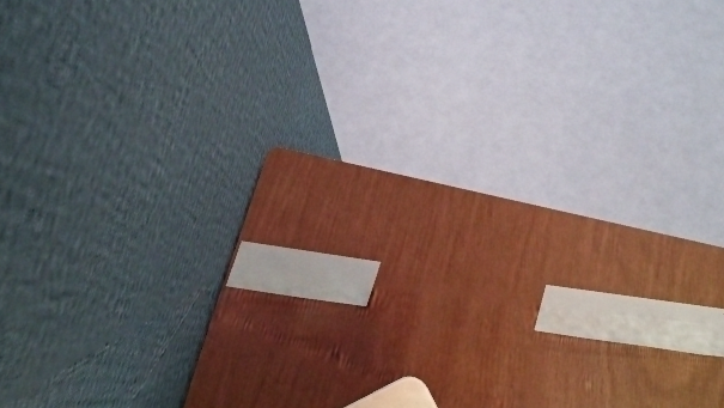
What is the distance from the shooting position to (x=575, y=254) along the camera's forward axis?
0.35 metres

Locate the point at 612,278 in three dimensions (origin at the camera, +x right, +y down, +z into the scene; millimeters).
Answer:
(156, 46, 341)

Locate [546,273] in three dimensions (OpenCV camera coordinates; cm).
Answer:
(11.6, 4.4, 34.5)

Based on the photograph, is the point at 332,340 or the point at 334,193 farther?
the point at 334,193

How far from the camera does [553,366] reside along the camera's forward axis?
329 millimetres

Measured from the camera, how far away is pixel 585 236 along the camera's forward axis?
0.35 m

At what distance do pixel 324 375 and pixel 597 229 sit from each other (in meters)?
0.20

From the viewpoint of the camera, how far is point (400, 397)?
234mm

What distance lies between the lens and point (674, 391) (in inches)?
12.60

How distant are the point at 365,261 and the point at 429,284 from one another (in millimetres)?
43

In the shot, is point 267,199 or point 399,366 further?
point 267,199

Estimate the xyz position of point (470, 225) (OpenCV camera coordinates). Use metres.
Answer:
(0.071, 0.014, 0.357)

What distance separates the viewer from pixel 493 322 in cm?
33.8

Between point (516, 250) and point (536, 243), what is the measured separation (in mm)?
14

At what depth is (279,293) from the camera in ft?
1.16

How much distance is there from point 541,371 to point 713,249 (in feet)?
0.44

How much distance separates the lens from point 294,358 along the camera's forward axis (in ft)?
1.12

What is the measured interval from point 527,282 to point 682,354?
9.8cm

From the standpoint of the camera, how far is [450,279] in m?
0.35

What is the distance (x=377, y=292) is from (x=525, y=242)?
10.0cm
